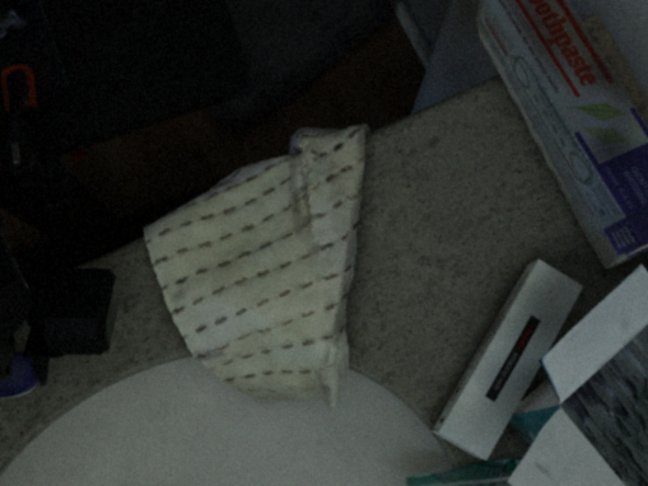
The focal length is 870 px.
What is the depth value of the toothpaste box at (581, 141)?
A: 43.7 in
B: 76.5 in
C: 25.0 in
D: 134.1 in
C
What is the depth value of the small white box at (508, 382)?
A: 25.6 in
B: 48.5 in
A
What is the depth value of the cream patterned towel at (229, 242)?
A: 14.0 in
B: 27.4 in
B
